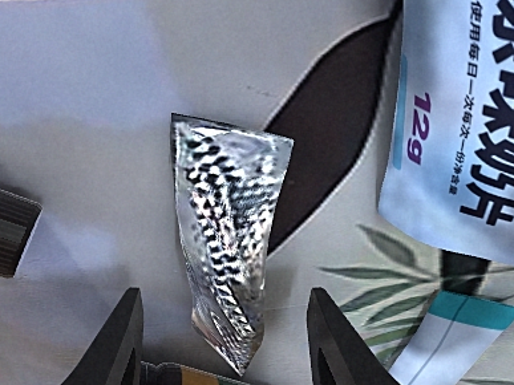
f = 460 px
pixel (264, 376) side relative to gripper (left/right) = right
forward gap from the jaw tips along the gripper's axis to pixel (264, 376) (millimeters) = 12
